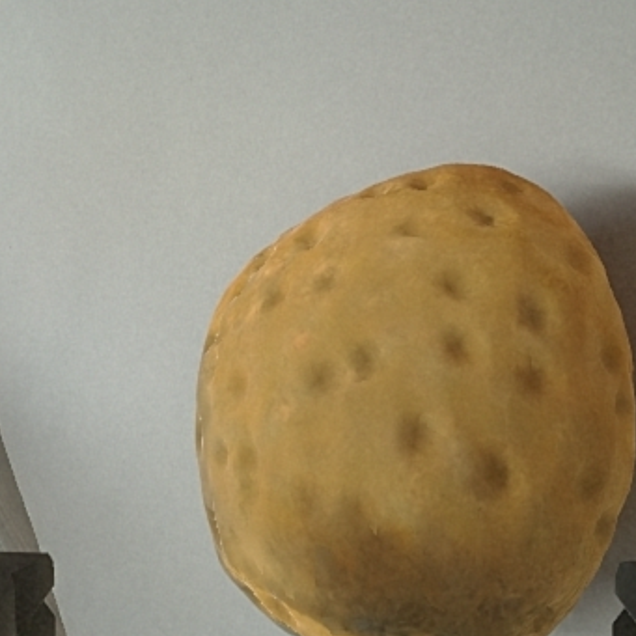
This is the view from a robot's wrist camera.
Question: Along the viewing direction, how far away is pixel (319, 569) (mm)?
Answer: About 104 mm.

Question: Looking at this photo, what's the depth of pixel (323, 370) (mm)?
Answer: About 113 mm.

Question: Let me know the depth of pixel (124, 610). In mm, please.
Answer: About 293 mm.

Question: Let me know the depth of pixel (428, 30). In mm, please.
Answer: About 199 mm.

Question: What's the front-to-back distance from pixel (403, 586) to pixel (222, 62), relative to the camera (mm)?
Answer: About 170 mm.

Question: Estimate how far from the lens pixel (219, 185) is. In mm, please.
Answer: About 267 mm.

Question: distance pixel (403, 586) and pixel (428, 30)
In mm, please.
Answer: About 168 mm.

